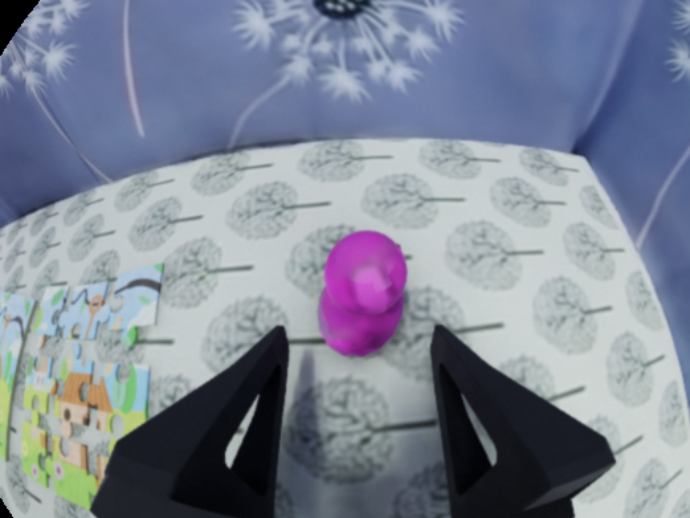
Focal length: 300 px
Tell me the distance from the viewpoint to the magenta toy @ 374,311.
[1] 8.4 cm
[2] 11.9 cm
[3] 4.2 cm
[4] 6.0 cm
2
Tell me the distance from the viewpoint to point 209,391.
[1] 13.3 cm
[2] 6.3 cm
2
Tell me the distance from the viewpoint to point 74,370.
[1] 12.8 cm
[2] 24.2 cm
1
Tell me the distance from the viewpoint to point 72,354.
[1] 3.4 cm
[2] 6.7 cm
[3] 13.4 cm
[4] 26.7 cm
3
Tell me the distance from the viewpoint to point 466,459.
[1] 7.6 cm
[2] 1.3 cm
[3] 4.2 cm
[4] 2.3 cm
1
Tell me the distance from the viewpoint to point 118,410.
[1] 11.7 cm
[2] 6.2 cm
1
